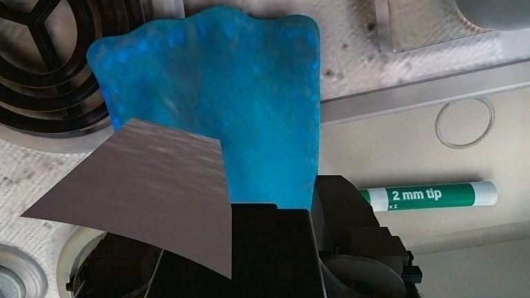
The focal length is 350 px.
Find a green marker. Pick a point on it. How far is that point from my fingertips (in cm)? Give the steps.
Where the fingertips would meet: pixel (252, 197), depth ≈ 14.3 cm
Green marker: pixel (419, 195), depth ≈ 25.3 cm
Ahead = object depth - fingertip depth = 25.3 - 14.3 = 11.0 cm
Right of the fingertips ≈ 11.8 cm
Down from the fingertips ≈ 1.4 cm
Distance = √(ahead² + right² + down²) = √(11.0² + 11.8² + 1.4²) = 16.2 cm
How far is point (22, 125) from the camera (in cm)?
16.5
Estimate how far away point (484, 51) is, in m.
0.17
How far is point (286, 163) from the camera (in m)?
0.18
